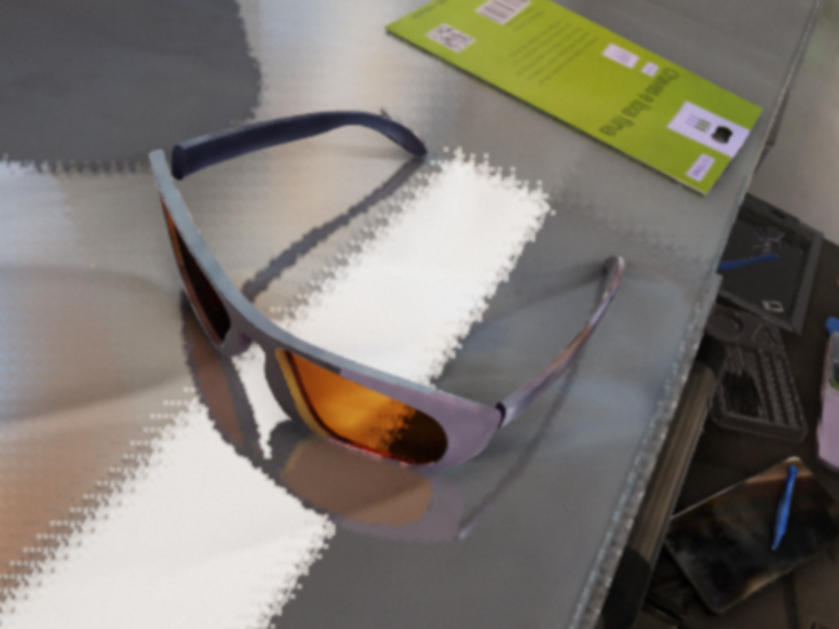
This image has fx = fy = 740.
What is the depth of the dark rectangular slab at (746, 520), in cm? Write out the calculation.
Actual size ≈ 7.6 cm
Edge pixels: (727, 489), (782, 577)
Apparent size = √((782 − 727)² + (577 − 489)²) = 104 px
Distance = focal length × actual size / apparent size = 740 × 7.6 / 104 = 54.1 cm
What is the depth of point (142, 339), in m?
0.245
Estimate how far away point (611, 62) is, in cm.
42.8
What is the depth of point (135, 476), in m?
0.217
